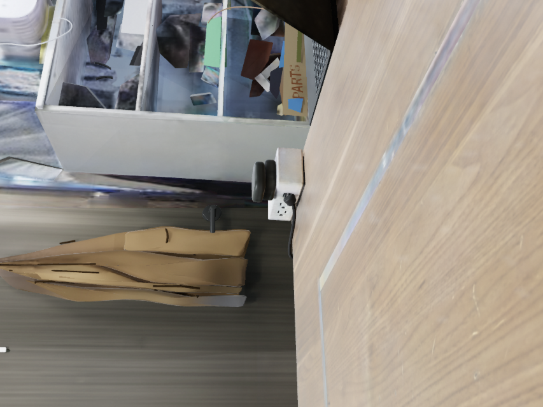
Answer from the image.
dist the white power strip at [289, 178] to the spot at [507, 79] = 64.5 centimeters
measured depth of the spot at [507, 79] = 31.6 centimeters
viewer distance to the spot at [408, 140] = 47.0 centimeters
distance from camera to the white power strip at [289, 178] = 95.2 centimeters
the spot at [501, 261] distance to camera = 31.4 centimeters
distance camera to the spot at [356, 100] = 64.1 centimeters
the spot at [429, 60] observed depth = 43.1 centimeters
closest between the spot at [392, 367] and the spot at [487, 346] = the spot at [487, 346]
